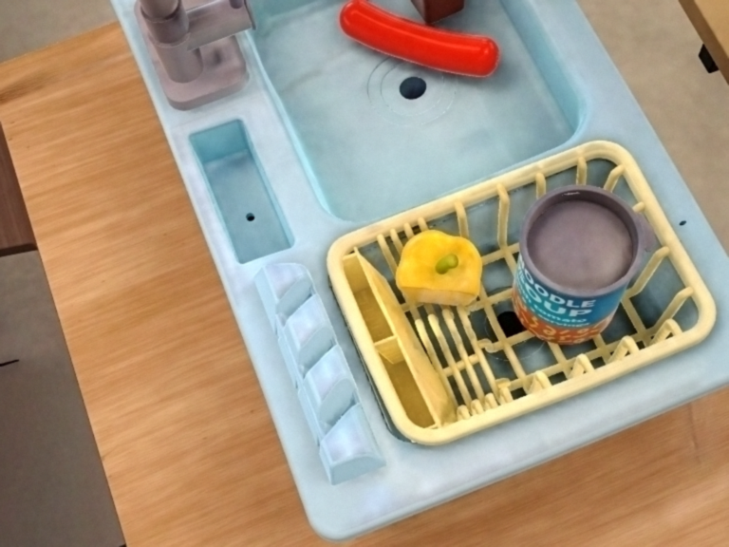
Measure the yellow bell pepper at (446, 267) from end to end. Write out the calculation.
True size ≈ 4.5 cm
Opposite edges: (399, 262), (481, 272)
Apparent size = √((481 − 399)² + (272 − 262)²) = 83 px
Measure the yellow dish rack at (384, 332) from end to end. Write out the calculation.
True size ≈ 18.6 cm
Opposite edges: (360, 352), (674, 232)
Apparent size = √((674 − 360)² + (352 − 232)²) = 336 px
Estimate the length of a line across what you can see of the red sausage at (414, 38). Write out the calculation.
True size ≈ 11.2 cm
Opposite edges: (338, 16), (498, 64)
Apparent size = √((498 − 338)² + (64 − 16)²) = 167 px
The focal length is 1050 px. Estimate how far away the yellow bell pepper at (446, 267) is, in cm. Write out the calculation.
Distance from the camera = focal length × true size / apparent size = 1050 × 4.5 / 83 = 56.9 cm
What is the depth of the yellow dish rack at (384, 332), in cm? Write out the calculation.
Distance from the camera = focal length × true size / apparent size = 1050 × 18.6 / 336 = 58.1 cm
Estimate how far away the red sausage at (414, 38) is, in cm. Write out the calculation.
Distance from the camera = focal length × true size / apparent size = 1050 × 11.2 / 167 = 70.4 cm
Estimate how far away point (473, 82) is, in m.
0.697
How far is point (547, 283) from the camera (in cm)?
53.8
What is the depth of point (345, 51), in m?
0.717
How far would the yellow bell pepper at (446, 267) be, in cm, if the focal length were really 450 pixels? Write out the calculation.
Distance from the camera = focal length × true size / apparent size = 450 × 4.5 / 83 = 24.4 cm
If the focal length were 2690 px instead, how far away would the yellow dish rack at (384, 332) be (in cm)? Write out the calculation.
Distance from the camera = focal length × true size / apparent size = 2690 × 18.6 / 336 = 148.9 cm
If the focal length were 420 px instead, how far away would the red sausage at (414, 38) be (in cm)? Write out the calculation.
Distance from the camera = focal length × true size / apparent size = 420 × 11.2 / 167 = 28.2 cm
